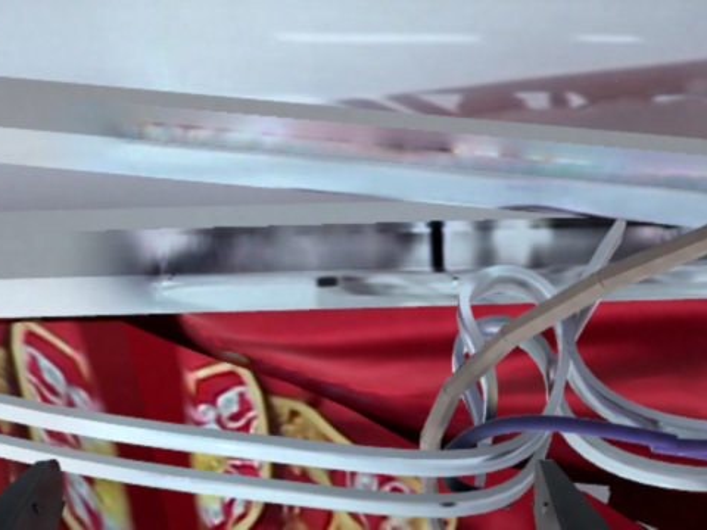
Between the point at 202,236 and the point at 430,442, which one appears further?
the point at 202,236

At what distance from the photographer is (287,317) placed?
0.670 metres

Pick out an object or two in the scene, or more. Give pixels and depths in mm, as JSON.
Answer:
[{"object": "thin cable", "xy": [598, 286], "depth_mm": 283}]

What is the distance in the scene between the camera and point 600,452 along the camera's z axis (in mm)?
345

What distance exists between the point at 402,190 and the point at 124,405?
0.432 metres

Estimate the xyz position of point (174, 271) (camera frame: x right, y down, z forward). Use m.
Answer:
(-0.061, 0.002, 0.380)

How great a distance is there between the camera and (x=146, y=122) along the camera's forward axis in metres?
0.345

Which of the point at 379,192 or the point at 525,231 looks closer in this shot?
the point at 379,192

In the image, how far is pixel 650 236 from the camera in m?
0.380

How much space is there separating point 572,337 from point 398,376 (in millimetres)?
369

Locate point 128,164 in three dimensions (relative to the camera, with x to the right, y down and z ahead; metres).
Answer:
(-0.071, -0.032, 0.353)

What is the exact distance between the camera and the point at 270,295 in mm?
390

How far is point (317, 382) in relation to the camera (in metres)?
0.734

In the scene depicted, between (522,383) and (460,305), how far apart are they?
0.368m

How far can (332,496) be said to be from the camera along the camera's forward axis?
1.104 feet

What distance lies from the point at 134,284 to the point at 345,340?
0.297 meters

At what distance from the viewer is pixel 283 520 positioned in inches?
28.71
